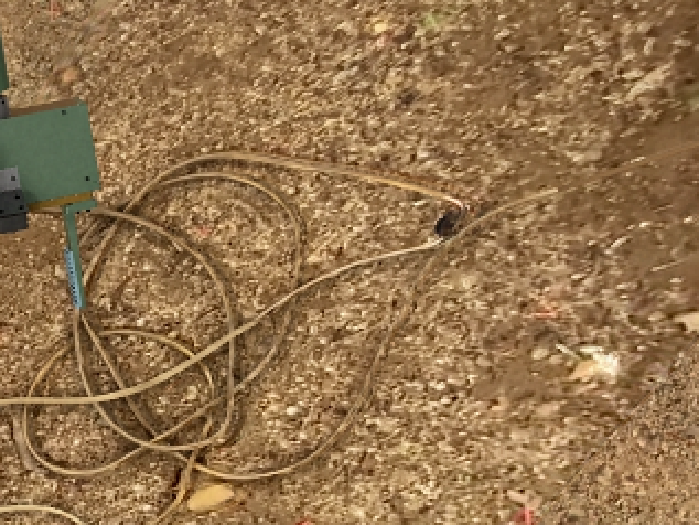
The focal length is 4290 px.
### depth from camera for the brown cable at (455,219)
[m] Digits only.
3.81

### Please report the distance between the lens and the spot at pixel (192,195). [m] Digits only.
3.83

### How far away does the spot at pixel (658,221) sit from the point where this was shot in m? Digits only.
3.84

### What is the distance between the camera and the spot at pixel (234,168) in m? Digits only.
3.84

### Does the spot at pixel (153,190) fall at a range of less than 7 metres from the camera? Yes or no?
Yes

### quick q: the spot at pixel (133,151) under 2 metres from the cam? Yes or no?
No

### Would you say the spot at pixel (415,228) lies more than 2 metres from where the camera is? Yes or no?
Yes

